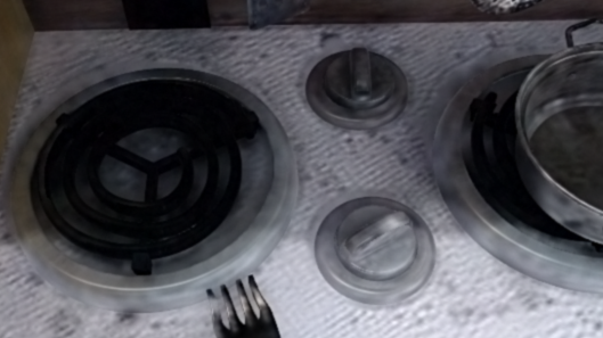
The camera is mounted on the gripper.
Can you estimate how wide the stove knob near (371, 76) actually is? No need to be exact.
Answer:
I'd estimate 4cm.
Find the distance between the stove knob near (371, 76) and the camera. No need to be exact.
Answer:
Maybe 36cm.
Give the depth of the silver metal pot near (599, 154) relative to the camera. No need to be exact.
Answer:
Estimated at 32cm.
